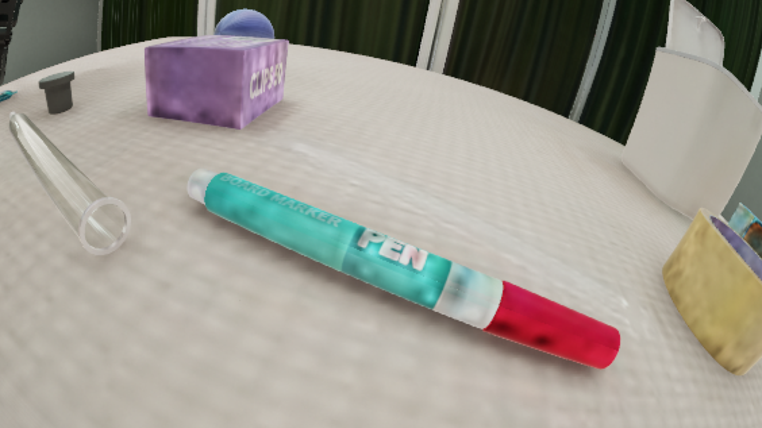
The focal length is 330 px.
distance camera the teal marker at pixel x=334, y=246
Somewhere near 8.6 cm.
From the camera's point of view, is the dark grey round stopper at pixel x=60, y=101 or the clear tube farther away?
The dark grey round stopper, by depth.
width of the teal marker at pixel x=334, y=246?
1.4 cm, roughly.
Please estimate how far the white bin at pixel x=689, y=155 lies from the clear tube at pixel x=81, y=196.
Roughly 45.2 cm.
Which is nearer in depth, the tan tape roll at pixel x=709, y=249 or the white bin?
Going with the tan tape roll.
